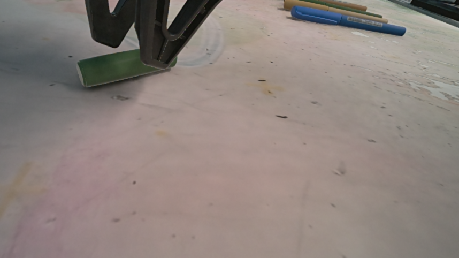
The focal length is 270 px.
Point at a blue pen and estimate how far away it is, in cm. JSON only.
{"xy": [367, 27], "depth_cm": 32.7}
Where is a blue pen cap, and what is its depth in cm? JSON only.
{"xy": [333, 18], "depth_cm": 32.6}
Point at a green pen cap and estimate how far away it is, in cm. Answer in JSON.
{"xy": [107, 70], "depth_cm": 13.0}
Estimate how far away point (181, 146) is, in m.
0.107
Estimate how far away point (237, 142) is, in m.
0.114
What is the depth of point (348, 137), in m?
0.128
